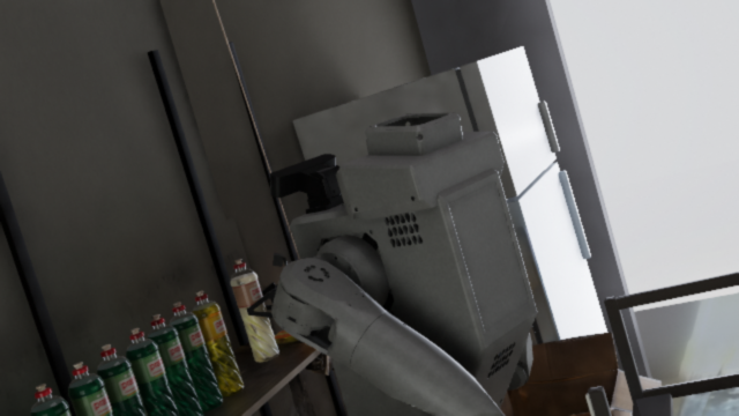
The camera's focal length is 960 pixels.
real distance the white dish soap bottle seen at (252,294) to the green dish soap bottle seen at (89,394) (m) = 0.55
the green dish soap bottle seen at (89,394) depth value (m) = 1.69
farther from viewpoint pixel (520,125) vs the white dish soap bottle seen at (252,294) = pixel (520,125)
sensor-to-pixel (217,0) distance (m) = 2.88
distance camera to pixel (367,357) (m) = 1.57
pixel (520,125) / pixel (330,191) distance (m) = 1.45
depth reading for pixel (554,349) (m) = 2.99
